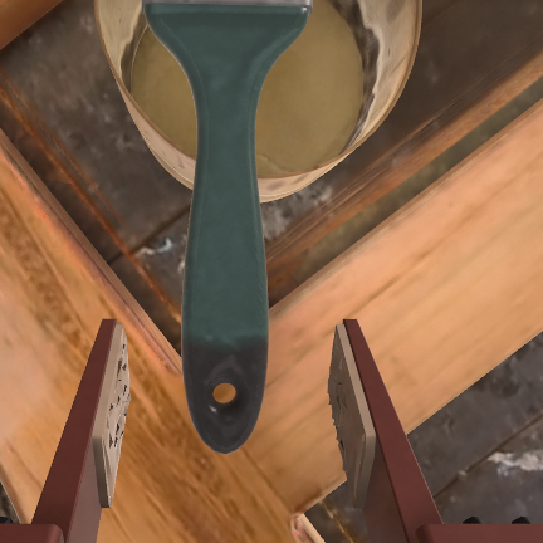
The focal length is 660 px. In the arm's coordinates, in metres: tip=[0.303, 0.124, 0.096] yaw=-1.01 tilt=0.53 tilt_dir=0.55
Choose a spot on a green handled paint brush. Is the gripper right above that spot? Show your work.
Green handled paint brush: at (220, 69)
Going straight down, the gripper lands at: (227, 349)
Offset right in the picture: about -0.003 m
Offset up in the picture: about 0.078 m
Picture right, in the arm's axes = (cos(yaw), sin(yaw)) = (cos(-1.01), sin(-1.01)) = (0.532, -0.847)
Picture up, in the arm's axes = (-sin(yaw), cos(yaw)) = (0.847, 0.532)
Move = offset right * picture right + offset up * picture up = -0.003 * (0.532, -0.847) + 0.078 * (0.847, 0.532) = (0.064, 0.044) m
Goal = tip + move = (0.303, 0.124) + (0.064, 0.044) = (0.367, 0.168) m
Distance to move = sqrt(0.064^2 + 0.044^2) = 0.078 m
Lined up (within 0.02 m)? 0.078 >= 0.02, so no
